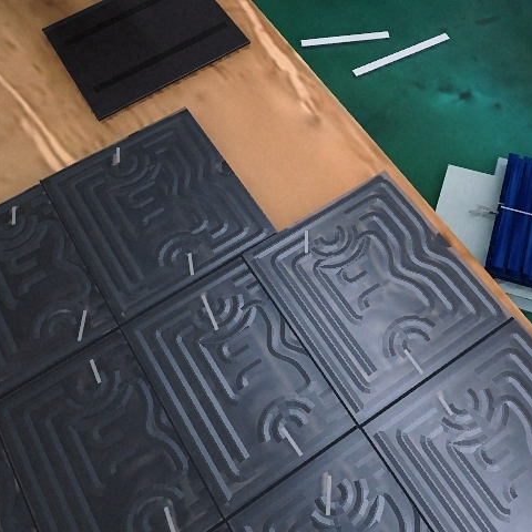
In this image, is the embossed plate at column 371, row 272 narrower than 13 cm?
Yes.
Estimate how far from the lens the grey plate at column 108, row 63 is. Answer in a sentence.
In camera coordinates, the grey plate at column 108, row 63 has a depth of 26.6 cm.
